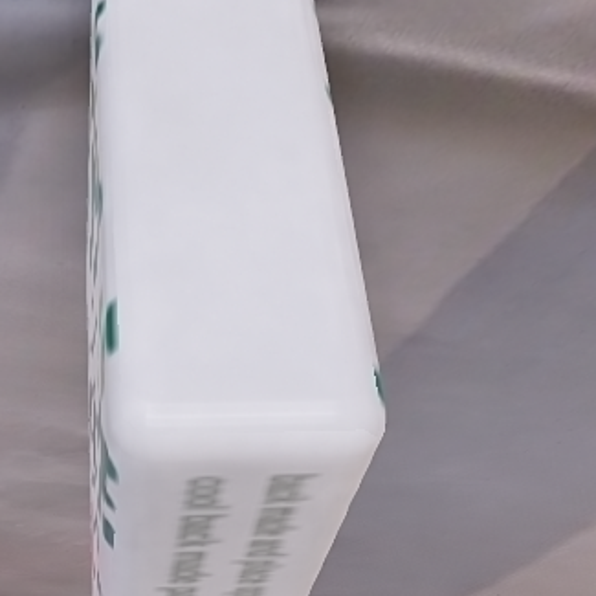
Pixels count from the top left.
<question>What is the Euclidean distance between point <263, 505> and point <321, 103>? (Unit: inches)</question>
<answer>1.2</answer>
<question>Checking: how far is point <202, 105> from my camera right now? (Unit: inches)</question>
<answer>3.5</answer>
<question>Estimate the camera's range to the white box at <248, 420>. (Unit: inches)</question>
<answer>3.0</answer>
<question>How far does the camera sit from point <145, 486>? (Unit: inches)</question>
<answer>3.1</answer>
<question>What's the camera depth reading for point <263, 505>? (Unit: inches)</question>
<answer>3.3</answer>
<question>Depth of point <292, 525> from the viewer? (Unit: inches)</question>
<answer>3.4</answer>
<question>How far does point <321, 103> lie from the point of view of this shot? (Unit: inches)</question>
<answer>3.6</answer>
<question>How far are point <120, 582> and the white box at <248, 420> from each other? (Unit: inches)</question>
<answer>1.0</answer>
